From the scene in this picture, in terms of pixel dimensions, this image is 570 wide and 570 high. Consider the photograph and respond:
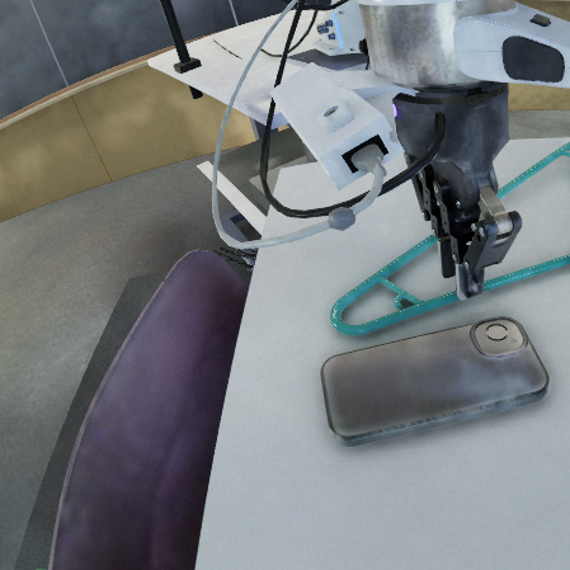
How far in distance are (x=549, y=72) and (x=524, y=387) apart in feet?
0.643

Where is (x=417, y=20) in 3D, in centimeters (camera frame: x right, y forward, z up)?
(6.1, 23.1, 13.7)

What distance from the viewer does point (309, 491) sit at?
29.6 centimetres

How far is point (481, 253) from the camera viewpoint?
11.85 inches

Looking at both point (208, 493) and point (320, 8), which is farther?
point (320, 8)

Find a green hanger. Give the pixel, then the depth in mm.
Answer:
(563, 260), 386 mm

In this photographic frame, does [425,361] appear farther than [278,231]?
No

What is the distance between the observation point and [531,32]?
0.700ft

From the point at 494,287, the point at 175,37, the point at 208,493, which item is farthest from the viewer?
the point at 175,37

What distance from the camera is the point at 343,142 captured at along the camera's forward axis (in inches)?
8.72

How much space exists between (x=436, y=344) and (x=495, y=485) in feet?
0.375

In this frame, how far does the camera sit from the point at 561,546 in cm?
22.0

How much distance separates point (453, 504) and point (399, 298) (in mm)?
181

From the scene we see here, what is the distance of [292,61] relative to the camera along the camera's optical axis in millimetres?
1062

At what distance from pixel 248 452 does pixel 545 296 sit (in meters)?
0.262

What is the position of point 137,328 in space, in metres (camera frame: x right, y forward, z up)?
(-0.135, 0.451, -0.035)

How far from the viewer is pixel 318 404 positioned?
34.8cm

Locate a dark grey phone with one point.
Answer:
[448, 370]

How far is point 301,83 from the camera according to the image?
0.997 ft
